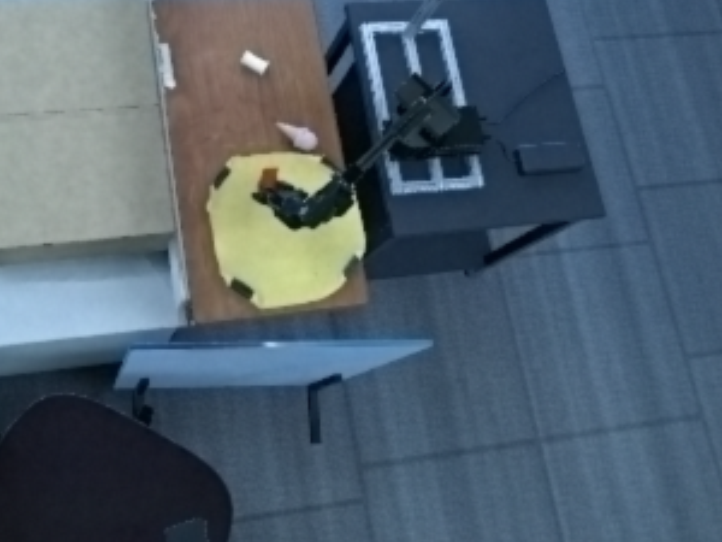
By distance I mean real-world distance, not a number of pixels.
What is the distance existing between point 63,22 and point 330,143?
22.52 inches

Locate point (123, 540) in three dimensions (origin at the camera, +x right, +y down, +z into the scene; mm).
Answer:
(-457, 516, 1672)

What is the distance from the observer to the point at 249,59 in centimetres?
167.0

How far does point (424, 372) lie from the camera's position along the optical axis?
241.5cm

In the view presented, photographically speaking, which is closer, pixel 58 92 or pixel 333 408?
pixel 58 92

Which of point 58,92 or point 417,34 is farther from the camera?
point 417,34

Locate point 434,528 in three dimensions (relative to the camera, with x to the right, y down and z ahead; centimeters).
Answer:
(17.3, 64.3, 232.6)

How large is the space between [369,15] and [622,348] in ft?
4.162

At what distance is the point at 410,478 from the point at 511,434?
0.308 metres

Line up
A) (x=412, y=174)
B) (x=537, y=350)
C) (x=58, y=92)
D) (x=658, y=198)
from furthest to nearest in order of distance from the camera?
(x=658, y=198), (x=537, y=350), (x=412, y=174), (x=58, y=92)

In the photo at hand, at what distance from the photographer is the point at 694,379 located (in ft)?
8.715

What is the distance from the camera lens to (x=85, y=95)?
5.097ft

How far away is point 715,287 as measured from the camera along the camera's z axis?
275.2cm

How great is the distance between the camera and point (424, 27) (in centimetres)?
187.7

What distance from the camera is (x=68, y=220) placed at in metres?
1.493

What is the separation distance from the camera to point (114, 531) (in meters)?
1.670

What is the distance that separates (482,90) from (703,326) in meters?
1.193

